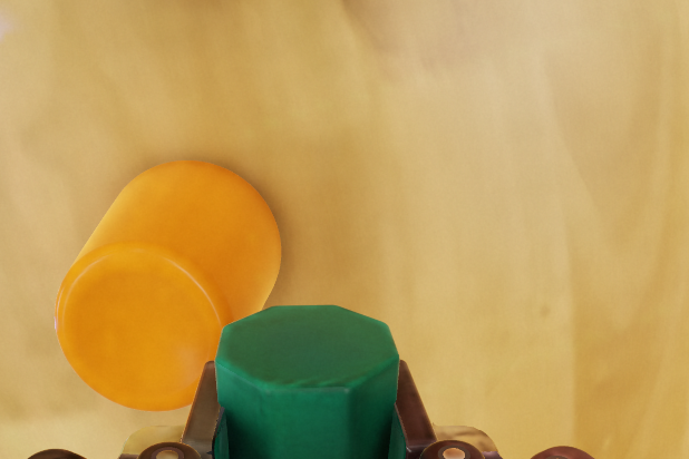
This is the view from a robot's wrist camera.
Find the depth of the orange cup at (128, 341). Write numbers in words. one hundred sixty-three millimetres
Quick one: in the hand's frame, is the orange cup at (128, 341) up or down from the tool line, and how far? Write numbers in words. up: one millimetre
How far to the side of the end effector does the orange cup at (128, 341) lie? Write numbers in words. left: fifty-two millimetres
